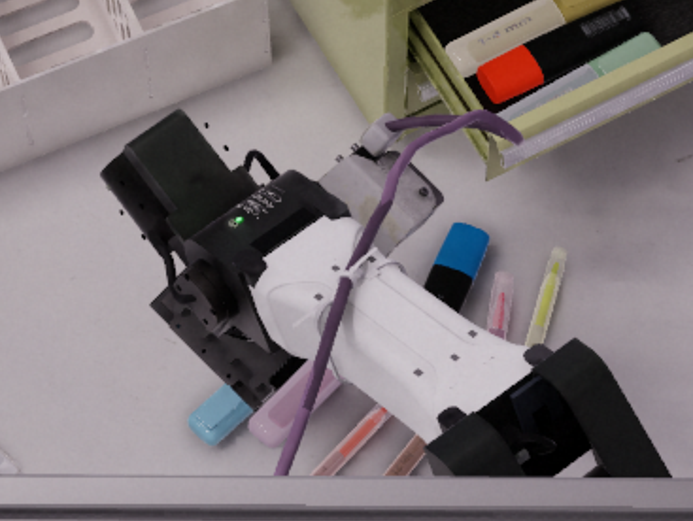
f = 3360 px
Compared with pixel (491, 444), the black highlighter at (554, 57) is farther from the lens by 0.5 metres.
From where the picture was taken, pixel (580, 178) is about 2.1 metres away.
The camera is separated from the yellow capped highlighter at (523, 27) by 2.0 metres.
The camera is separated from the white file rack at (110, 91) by 2.1 metres.
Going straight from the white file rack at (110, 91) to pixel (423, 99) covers 0.2 metres.
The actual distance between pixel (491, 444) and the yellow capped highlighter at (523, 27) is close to 0.6 metres.
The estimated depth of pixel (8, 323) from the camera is 2.1 metres.
